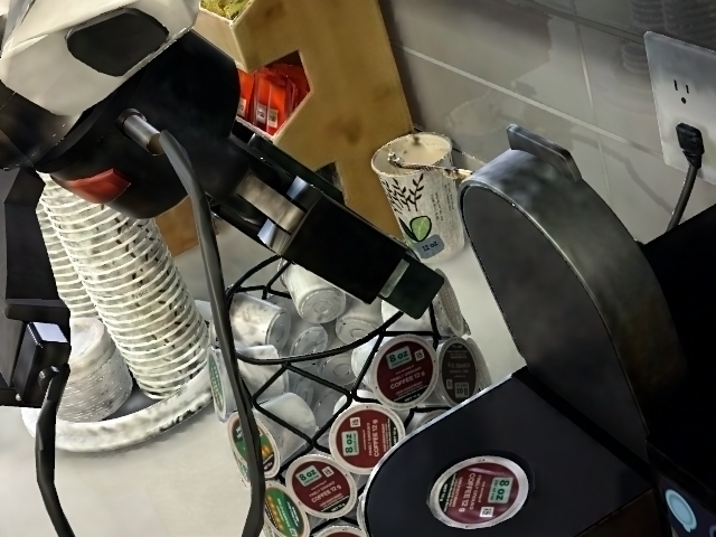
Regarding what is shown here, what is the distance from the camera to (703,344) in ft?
2.115

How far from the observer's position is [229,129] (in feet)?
1.553

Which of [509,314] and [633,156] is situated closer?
[509,314]

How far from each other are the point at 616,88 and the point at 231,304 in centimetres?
36.6

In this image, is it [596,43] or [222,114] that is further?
[596,43]

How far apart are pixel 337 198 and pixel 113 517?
75.2 cm

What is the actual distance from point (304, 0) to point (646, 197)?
40.6 cm

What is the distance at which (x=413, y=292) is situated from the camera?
1.775ft

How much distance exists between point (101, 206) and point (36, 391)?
0.800m

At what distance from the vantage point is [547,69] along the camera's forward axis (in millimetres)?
1128

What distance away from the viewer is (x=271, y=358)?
879 millimetres

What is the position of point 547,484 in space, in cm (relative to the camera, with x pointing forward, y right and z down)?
(63.8, 9.3, 10.7)

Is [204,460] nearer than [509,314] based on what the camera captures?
No

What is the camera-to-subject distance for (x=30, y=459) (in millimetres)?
1294

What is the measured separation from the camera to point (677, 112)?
980 mm

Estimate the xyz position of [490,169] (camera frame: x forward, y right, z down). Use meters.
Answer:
(0.600, 0.061, -0.046)

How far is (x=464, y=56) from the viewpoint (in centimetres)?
125.1
